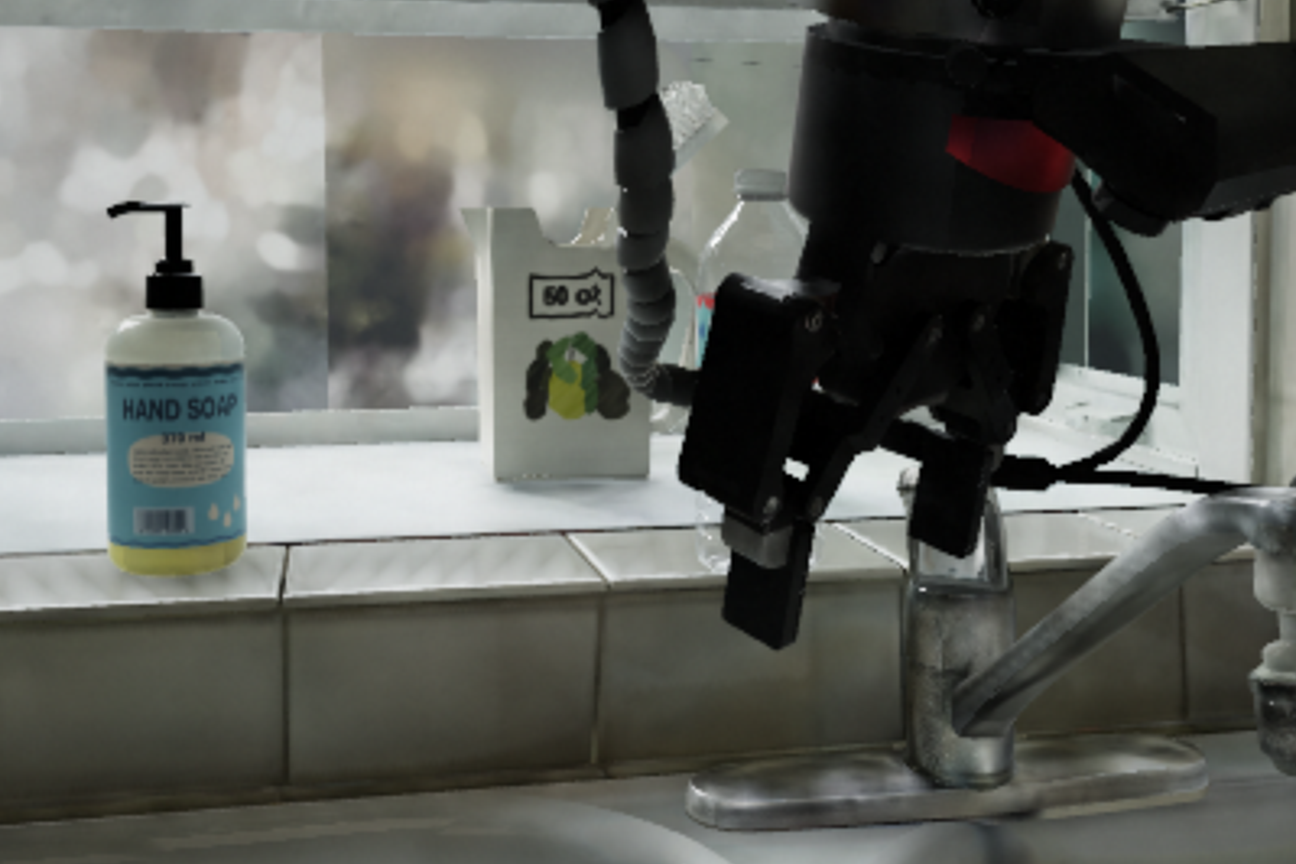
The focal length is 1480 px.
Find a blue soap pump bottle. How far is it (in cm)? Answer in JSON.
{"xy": [199, 511], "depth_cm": 71.5}
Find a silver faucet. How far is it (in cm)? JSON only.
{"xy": [969, 768], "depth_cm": 65.4}
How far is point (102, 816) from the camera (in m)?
0.657
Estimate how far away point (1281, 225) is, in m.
0.888
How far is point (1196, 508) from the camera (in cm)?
47.5
